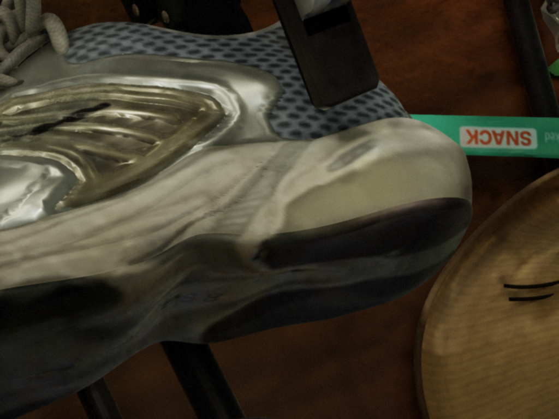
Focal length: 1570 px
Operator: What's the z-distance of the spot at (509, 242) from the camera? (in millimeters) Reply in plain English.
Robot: Roughly 908 millimetres.
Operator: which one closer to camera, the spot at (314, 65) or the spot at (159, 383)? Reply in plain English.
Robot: The spot at (314, 65) is nearer.
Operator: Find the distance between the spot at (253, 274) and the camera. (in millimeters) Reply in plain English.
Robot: 476 millimetres from the camera.
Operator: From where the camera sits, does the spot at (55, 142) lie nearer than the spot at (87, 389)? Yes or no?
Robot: yes
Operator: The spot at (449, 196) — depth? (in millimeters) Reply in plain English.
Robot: Maybe 479 millimetres.
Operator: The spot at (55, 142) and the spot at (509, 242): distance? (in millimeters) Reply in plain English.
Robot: I'd say 499 millimetres.
